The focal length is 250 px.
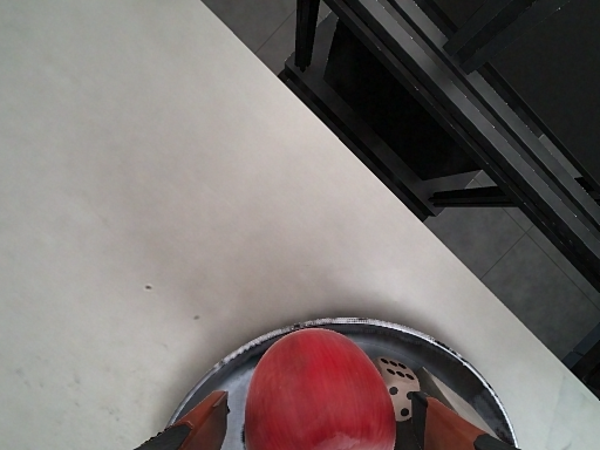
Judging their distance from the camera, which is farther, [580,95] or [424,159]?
[424,159]

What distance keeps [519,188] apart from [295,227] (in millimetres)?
207

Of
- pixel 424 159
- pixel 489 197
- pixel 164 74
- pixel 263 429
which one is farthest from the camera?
pixel 424 159

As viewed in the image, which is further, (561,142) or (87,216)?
(561,142)

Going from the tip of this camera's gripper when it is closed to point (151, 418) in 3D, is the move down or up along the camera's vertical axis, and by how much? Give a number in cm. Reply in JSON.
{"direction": "down", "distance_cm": 3.8}

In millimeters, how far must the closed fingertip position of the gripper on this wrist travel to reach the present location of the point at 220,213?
132

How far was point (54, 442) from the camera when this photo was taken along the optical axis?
176 millimetres

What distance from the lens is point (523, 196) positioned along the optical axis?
0.22 meters

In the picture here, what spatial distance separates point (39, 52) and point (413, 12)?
259mm

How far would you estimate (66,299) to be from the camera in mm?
169

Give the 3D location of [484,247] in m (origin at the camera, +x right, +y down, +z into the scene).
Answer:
(0.720, 0.089, 0.963)

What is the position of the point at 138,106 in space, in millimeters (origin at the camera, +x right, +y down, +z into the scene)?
(-106, -78, 162)

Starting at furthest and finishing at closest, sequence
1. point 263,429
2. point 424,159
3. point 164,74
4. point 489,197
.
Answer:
point 424,159 > point 489,197 > point 164,74 > point 263,429

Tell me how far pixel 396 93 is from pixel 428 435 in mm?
523

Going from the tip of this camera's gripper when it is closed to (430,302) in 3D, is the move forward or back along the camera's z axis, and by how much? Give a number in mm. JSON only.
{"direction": "forward", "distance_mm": 48}

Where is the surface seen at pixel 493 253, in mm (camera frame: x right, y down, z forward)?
(759, 112, 967)

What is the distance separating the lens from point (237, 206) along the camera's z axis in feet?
0.56

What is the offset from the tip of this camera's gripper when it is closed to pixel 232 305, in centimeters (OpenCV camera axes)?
(-5.8, -4.5, 4.1)

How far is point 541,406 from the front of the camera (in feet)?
0.63

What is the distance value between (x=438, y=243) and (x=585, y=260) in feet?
0.57

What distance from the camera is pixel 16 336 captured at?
0.17 meters

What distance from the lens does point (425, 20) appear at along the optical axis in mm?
188

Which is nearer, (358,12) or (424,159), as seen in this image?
(358,12)

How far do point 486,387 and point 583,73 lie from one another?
24.6cm

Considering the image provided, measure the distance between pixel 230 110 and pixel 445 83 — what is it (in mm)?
166

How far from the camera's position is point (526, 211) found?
0.750 feet

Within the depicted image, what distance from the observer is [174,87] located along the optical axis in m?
0.16
